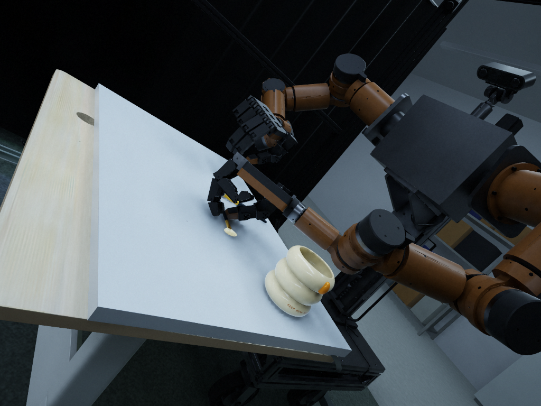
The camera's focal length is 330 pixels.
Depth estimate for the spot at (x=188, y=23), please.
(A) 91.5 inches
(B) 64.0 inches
B
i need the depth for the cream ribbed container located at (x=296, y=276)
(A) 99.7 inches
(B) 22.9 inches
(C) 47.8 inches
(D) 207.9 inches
B
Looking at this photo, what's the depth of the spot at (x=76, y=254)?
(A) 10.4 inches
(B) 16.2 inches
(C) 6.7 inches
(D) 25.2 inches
B
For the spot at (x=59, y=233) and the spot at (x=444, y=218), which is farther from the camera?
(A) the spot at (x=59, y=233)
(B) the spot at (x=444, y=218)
B
